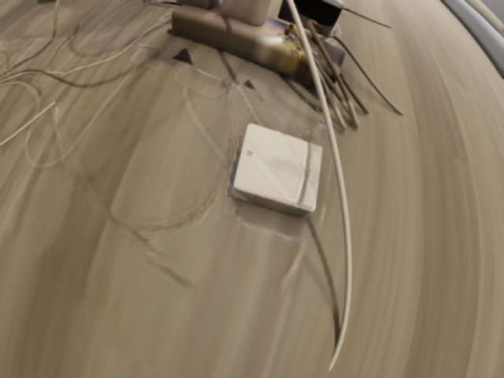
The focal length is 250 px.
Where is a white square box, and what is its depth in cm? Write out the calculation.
Pixel: (285, 165)
Edges: (238, 159), (318, 182)
Size in the image = √((318 - 238)² + (182 - 159)²) = 83 px
Actual size ≈ 5.6 cm
Distance from the camera = focal length · actual size / size in the image = 250 · 5.6 / 83 = 16.9 cm
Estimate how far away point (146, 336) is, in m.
0.12
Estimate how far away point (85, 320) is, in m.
0.11
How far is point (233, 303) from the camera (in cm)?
13.6
